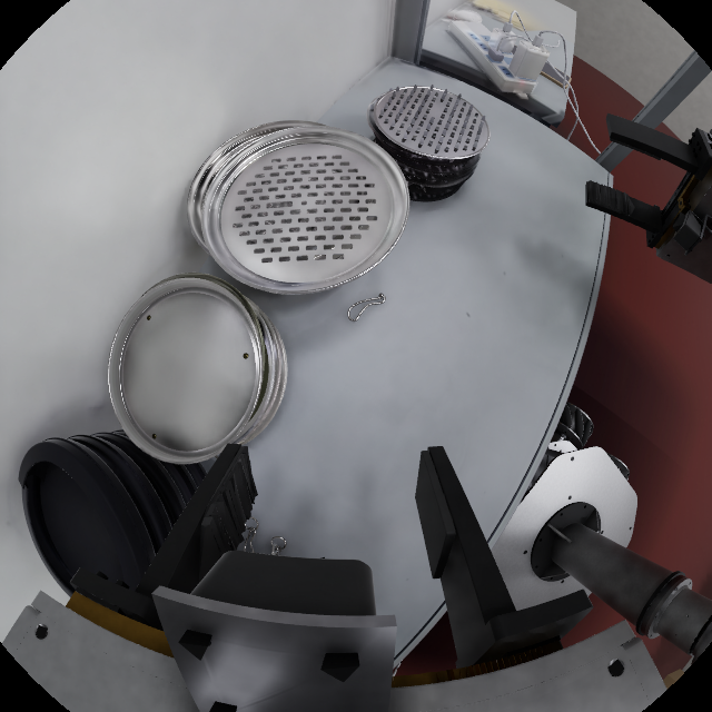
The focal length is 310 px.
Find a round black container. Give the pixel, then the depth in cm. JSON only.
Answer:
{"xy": [30, 501], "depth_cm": 14.7}

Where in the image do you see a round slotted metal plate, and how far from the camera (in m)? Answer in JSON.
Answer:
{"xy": [365, 253], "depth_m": 0.207}

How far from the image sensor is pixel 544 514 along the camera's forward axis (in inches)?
25.30

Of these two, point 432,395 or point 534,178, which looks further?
point 534,178

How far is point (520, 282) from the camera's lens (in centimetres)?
30.3

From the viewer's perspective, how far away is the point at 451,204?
314 millimetres

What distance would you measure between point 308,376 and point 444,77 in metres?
0.50

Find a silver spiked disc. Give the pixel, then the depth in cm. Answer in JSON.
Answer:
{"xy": [462, 128], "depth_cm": 24.2}

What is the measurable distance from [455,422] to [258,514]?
21.4cm

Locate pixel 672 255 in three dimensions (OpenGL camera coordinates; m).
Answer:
(0.307, 0.098, -0.183)

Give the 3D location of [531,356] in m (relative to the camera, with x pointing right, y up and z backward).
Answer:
(0.183, -0.001, -0.293)

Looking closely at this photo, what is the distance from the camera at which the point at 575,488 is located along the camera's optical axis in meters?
0.65

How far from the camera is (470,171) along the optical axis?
0.28 meters

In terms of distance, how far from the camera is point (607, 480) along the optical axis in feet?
2.13

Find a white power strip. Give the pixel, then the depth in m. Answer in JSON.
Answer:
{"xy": [473, 40], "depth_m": 0.329}

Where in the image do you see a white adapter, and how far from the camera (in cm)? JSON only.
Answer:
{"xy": [532, 58], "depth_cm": 26.9}

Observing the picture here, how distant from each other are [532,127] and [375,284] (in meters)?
0.37

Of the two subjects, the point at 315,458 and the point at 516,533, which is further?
the point at 516,533

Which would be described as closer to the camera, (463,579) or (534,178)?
(463,579)

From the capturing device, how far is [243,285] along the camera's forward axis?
11.93 inches

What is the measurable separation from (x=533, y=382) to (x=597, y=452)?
65.2cm

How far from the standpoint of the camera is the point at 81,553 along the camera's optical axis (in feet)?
0.50
